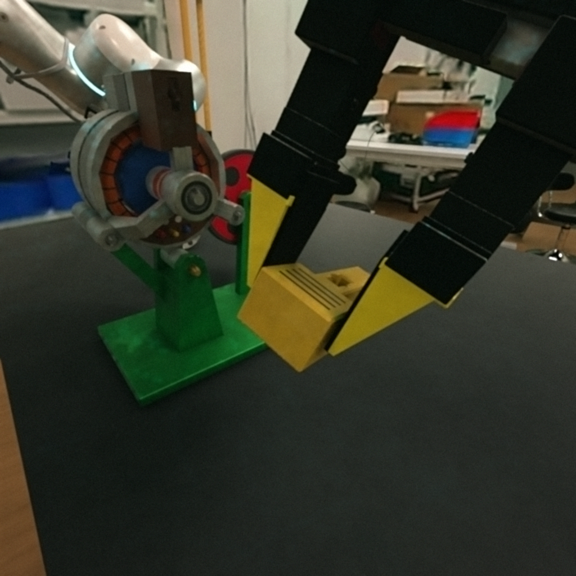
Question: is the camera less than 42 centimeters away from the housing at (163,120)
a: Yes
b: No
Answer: a

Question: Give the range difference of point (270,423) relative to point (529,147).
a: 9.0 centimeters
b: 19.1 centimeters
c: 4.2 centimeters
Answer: b

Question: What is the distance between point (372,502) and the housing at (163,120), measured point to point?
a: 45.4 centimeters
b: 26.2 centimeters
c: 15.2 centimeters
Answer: b

